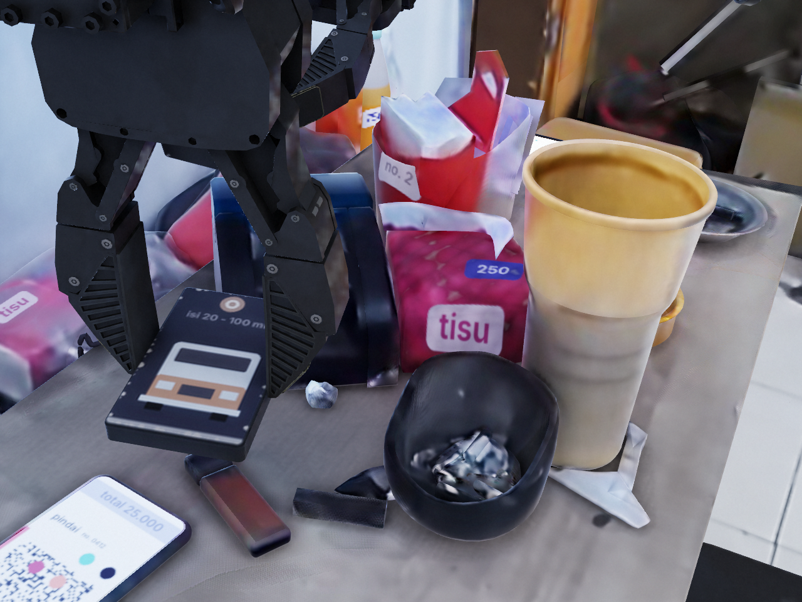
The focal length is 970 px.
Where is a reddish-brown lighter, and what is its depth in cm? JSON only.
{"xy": [261, 520], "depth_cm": 50.3}
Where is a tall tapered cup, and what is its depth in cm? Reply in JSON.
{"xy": [601, 305], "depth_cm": 48.8}
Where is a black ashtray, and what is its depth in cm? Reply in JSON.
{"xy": [504, 399], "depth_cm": 54.5}
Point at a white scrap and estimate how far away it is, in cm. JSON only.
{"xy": [611, 491], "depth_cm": 54.2}
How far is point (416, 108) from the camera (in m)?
0.729
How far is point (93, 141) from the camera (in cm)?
35.9
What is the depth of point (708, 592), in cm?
96.8
